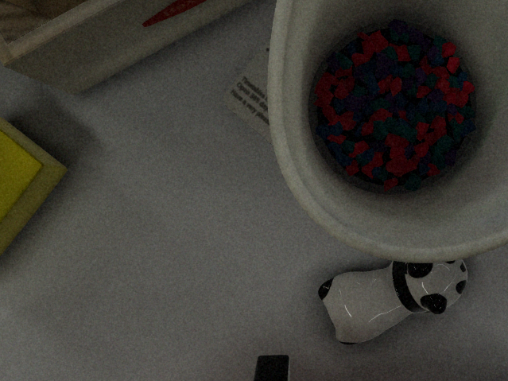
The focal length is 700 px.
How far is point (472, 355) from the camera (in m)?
0.271
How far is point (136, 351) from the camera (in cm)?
26.7
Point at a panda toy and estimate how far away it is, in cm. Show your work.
Position in the image: (347, 307)
Edges: (329, 316), (465, 266)
Apparent size = sqrt((465 - 329)^2 + (316 - 266)^2) = 145 px
Actual size: about 5.3 cm
Depth = focal length * actual size / apparent size = 700 * 5.3 / 145 = 25.6 cm
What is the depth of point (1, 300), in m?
0.263
